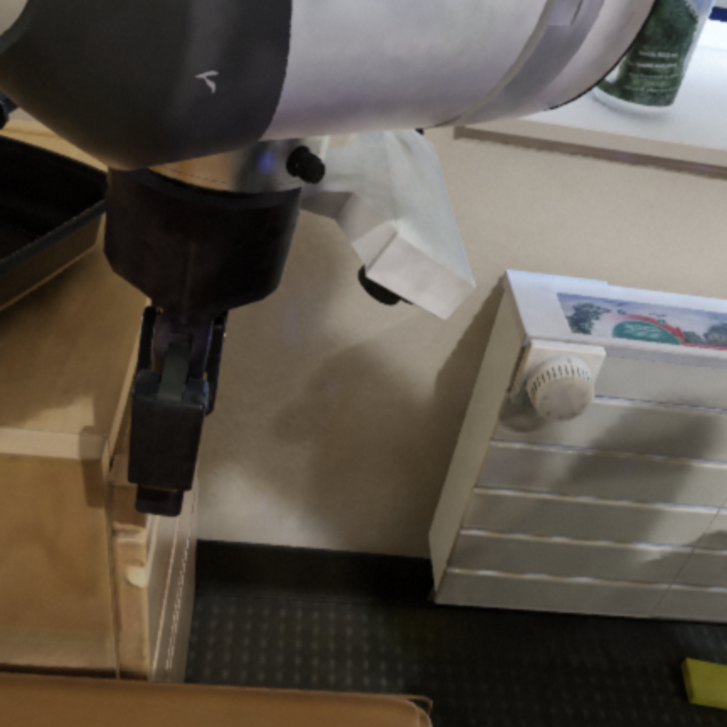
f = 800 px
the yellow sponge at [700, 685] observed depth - 119 centimetres
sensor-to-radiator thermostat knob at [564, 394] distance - 78 centimetres
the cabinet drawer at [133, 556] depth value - 45 centimetres
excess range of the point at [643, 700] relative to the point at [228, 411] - 17 centimetres
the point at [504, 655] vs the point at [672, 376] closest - the point at [672, 376]
